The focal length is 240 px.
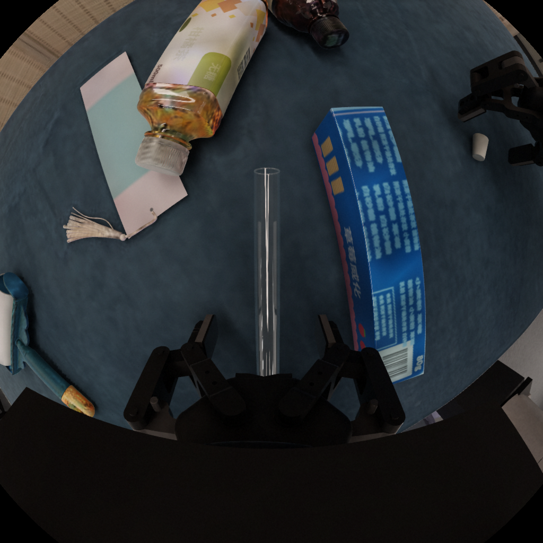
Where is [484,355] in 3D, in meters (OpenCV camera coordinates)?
(0.287, 0.113, 0.215)

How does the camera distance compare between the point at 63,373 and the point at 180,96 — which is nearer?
the point at 180,96

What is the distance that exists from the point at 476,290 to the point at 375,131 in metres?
0.21

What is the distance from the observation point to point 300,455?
0.079 ft

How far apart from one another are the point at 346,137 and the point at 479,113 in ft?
0.51

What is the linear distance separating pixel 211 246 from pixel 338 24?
8.85 inches

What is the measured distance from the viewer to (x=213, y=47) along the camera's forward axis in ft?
0.37

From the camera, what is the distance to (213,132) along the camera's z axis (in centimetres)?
16.2

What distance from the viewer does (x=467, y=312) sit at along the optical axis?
0.668ft

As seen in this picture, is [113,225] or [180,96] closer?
[180,96]

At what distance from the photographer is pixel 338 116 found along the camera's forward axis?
12.4 centimetres

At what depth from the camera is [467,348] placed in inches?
8.33

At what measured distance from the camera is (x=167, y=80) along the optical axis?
0.12m

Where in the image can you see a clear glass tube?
[265,253]

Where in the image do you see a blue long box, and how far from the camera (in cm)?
(388, 217), 13.6 cm

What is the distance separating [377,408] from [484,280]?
8.91 inches

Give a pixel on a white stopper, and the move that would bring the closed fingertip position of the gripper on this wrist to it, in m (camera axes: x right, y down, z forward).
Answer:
[480, 143], offset (0.226, -0.177, -0.030)

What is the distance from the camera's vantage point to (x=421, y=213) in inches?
7.33

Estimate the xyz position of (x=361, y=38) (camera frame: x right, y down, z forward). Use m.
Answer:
(0.097, -0.250, 0.153)

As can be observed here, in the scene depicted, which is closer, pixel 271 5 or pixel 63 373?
pixel 271 5

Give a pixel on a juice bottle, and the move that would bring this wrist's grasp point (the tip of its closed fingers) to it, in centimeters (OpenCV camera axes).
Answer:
(215, 35), offset (-3.7, -21.4, -7.7)
